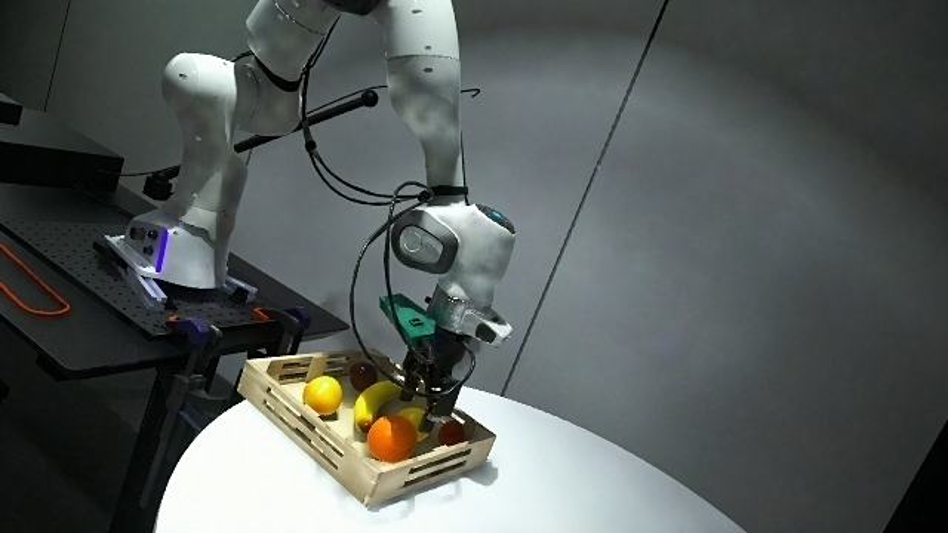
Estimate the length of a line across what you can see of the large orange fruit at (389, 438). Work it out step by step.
True size ≈ 7.2 cm
Edge pixels: (367, 438), (417, 438)
Apparent size = 417 − 367 = 50 px
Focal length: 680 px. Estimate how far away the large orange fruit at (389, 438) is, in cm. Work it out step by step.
Distance = focal length × true size ÷ apparent size = 680 × 7.2 ÷ 50 = 97.9 cm
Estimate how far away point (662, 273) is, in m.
1.79
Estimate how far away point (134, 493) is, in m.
1.25
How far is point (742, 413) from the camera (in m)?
1.72
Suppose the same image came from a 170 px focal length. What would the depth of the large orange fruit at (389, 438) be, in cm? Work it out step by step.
Distance = focal length × true size ÷ apparent size = 170 × 7.2 ÷ 50 = 24.5 cm
